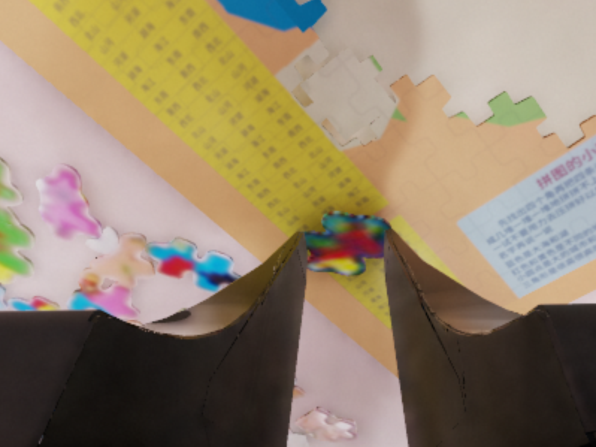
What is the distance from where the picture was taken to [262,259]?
0.175 metres

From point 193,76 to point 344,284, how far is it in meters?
0.102

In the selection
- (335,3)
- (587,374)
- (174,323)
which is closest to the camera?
(587,374)

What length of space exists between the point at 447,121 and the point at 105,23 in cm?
11.4

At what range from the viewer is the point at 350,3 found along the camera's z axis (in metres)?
0.116

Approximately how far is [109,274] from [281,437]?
0.113 metres

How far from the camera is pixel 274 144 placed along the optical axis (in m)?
0.144

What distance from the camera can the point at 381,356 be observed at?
0.202 meters

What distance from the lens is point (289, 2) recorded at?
117 millimetres

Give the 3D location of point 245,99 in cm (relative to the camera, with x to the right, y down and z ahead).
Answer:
(-1.7, -4.2, 13.6)

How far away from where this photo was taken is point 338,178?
14.9 centimetres

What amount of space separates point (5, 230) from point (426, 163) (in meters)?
0.171

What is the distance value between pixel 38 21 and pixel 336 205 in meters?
0.113

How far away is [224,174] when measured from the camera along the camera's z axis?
15.3 cm

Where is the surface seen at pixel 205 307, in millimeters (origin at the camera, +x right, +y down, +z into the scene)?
(-18, 16, 86)

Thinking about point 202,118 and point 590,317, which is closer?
point 590,317

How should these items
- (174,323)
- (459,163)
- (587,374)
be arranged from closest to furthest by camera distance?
(587,374), (174,323), (459,163)

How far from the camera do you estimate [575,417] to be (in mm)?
27

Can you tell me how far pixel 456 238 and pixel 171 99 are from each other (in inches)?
4.66

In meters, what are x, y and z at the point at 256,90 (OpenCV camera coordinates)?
(-0.013, -0.045, 0.134)

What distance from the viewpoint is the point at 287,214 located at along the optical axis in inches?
6.33

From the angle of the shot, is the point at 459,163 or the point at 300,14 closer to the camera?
the point at 300,14
